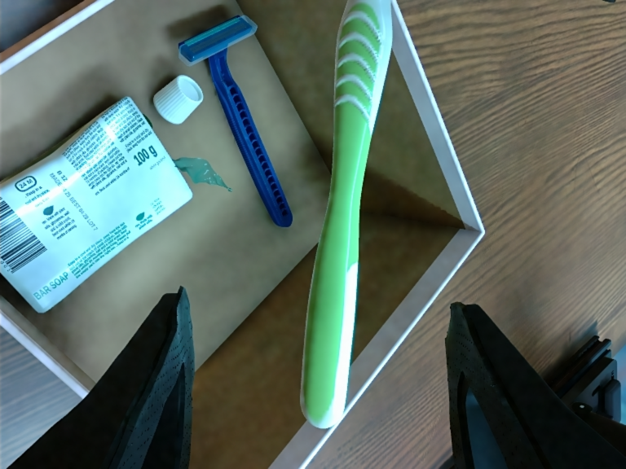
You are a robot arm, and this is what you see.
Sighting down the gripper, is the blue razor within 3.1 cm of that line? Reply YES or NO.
NO.

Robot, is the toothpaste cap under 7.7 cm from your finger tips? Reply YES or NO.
NO.

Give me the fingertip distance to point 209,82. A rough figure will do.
21 cm.

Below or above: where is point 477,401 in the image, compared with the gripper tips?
Below.

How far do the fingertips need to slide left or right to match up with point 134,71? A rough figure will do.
Left by 9 cm.

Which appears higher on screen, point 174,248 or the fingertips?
Point 174,248.

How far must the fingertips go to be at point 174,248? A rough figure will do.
20 cm.

